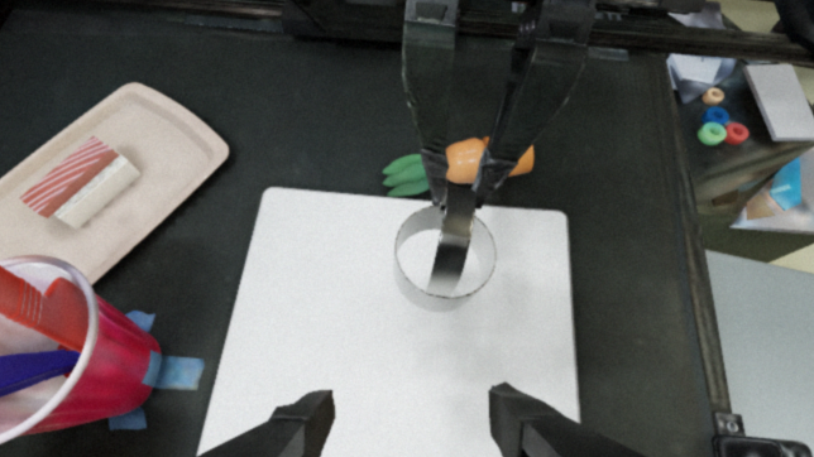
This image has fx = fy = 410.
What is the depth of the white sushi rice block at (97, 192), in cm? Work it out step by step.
True size ≈ 7.2 cm
Endpoints: (67, 223), (128, 161)
Size in the image = √((128 − 67)² + (223 − 161)²) = 87 px
Distance from the camera = focal length × true size ÷ size in the image = 410 × 7.2 ÷ 87 = 33.9 cm
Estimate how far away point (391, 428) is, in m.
0.300
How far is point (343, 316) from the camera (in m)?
0.331
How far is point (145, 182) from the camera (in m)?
0.381
